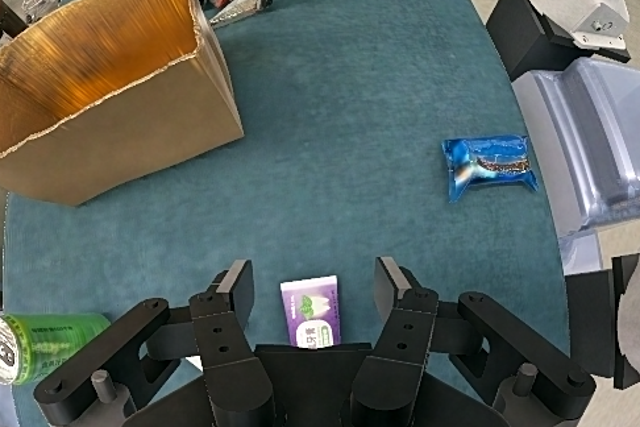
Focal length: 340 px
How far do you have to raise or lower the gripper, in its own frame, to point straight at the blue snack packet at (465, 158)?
5.0 centimetres up
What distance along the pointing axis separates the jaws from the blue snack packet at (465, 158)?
16.8 centimetres
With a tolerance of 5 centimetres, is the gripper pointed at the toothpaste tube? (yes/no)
no
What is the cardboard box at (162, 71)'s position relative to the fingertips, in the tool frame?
10.2 centimetres to the left, then 11.3 centimetres up, then 7.6 centimetres forward
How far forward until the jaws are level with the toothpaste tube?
12.1 centimetres
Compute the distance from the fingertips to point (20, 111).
36.8 centimetres
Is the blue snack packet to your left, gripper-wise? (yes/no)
no
